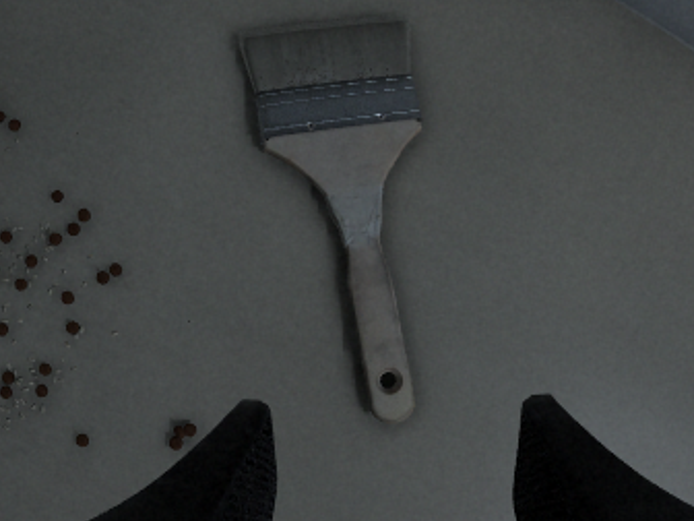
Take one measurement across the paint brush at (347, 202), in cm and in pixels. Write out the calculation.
Actual span ≈ 22.7 cm
Edges: (323, 22), (376, 419)
Apparent span = √((376 - 323)² + (419 - 22)²) = 401 px
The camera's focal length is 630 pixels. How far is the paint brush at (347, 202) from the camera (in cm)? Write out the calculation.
Distance from the camera = focal length × actual span / apparent span = 630 × 22.7 / 401 = 35.7 cm
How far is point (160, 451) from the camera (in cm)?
32.2
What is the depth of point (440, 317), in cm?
35.0
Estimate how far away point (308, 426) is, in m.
0.333
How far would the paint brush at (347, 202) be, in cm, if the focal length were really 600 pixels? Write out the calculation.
Distance from the camera = focal length × actual span / apparent span = 600 × 22.7 / 401 = 34.0 cm
